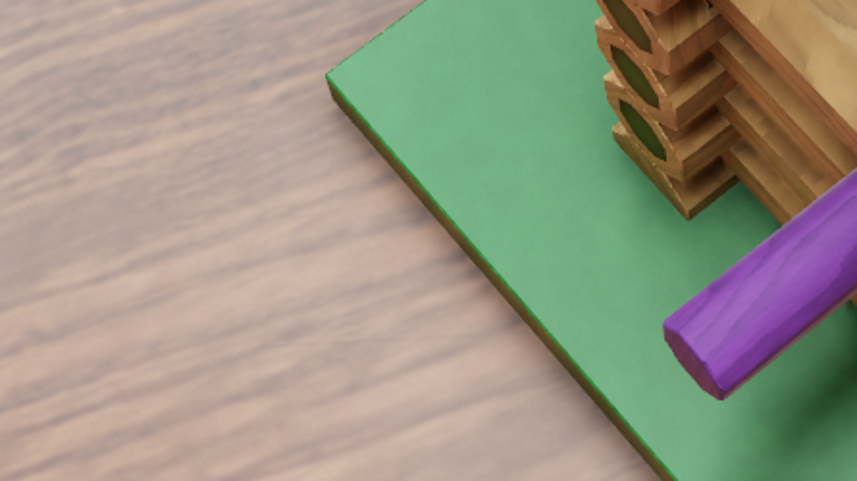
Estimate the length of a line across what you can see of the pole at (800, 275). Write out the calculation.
Actual size ~ 1.4 cm
Opposite edges: (769, 236), (831, 313)
Size in pixels = sqrt((831 - 769)**2 + (313 - 236)**2) = 99 px
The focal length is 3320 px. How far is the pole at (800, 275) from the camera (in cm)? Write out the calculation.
Distance from the camera = focal length * actual size / size in pixels = 3320 * 1.4 / 99 = 46.9 cm
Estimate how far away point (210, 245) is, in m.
0.568
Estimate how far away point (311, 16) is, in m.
0.588
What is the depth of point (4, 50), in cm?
58.9
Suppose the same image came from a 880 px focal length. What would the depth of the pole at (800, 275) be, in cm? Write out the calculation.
Distance from the camera = focal length * actual size / size in pixels = 880 * 1.4 / 99 = 12.4 cm
